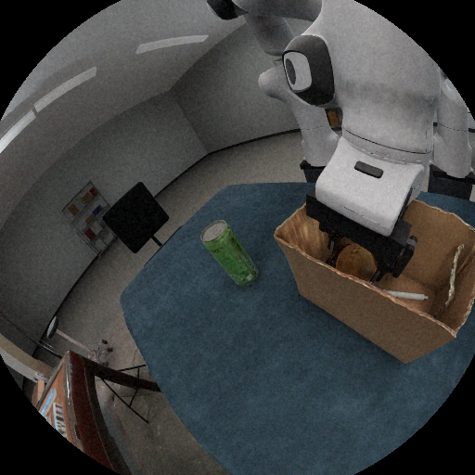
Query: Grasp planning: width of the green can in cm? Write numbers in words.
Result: Five centimetres.
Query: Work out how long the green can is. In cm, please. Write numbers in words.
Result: Fifteen centimetres.
